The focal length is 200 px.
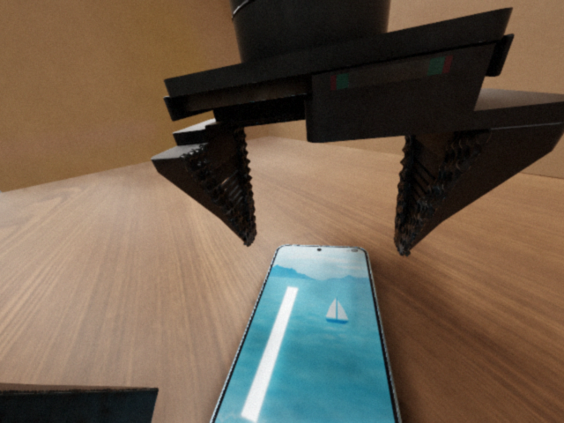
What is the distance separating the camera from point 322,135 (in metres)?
0.068

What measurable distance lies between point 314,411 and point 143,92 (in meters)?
0.768

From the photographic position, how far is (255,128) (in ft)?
2.515

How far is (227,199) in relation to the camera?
0.114 meters

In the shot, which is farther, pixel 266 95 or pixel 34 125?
pixel 34 125

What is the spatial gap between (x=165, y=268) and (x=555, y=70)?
428 millimetres

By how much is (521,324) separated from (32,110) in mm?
881

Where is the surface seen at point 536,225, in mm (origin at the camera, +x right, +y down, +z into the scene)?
(206, 11, 170)

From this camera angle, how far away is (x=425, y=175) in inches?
3.88

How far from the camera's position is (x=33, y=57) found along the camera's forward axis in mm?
453

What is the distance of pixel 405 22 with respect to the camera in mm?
305

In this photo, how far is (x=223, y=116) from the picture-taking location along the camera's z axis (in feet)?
0.327

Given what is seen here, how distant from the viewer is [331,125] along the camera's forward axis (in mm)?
65

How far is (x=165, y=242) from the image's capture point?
0.210 m

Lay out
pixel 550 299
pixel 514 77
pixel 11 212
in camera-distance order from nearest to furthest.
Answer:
pixel 550 299, pixel 514 77, pixel 11 212

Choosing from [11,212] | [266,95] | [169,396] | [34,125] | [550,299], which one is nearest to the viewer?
[266,95]

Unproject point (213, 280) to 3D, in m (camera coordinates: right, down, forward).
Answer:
(-0.053, 0.053, 0.155)

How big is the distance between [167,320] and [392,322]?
0.446 feet

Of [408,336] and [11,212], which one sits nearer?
[408,336]

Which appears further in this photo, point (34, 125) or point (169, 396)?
point (34, 125)

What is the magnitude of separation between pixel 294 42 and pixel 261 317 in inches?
4.92

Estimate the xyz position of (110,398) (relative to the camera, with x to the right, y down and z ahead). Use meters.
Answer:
(-0.046, 0.050, 0.053)

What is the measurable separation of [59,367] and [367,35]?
212 mm
